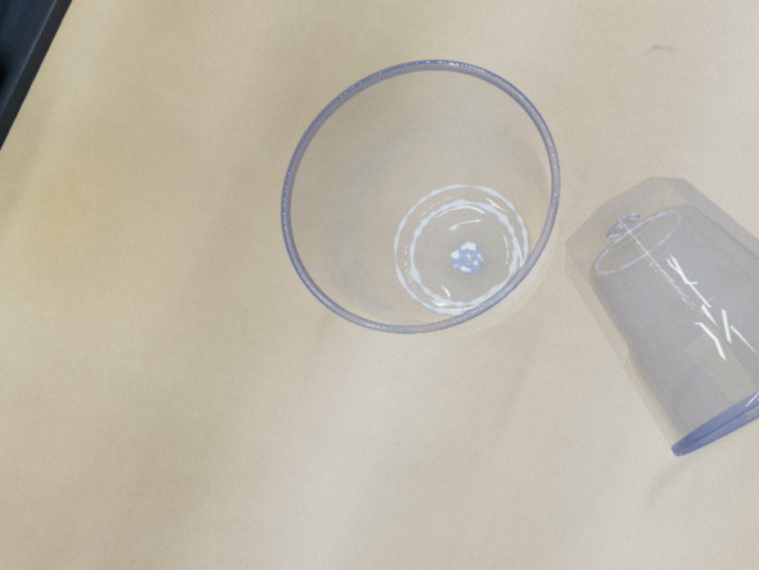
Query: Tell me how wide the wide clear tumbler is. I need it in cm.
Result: 8.5 cm
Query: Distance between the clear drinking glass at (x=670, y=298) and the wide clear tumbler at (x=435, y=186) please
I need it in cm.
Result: 10.1 cm
